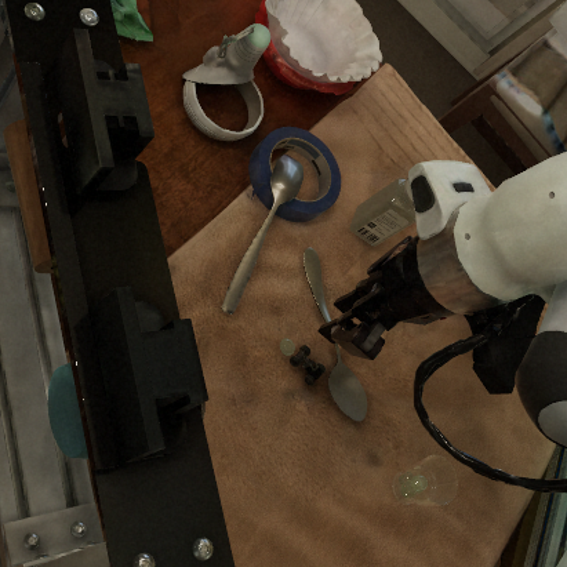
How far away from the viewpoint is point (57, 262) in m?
0.589

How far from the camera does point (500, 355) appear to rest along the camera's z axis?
0.764 meters

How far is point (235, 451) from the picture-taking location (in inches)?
35.96

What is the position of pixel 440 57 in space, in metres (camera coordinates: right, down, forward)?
(0.424, -0.610, 2.492)

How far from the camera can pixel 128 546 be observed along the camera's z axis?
558mm

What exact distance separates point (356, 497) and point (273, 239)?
28.9 centimetres

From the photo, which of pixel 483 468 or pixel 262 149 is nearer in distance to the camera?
pixel 483 468

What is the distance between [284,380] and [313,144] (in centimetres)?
27.9

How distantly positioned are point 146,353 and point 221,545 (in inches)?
5.29

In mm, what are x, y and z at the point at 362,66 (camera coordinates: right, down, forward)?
(93, -256, 1096)

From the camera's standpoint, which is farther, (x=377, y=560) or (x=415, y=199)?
(x=377, y=560)

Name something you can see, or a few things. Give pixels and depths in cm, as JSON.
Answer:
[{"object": "metal spoon", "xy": [342, 382], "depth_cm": 100.5}]

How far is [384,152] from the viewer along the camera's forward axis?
3.776 feet

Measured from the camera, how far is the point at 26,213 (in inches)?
28.18

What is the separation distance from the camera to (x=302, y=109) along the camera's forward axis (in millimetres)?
1108

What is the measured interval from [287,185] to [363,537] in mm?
379

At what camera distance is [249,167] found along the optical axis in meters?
1.035
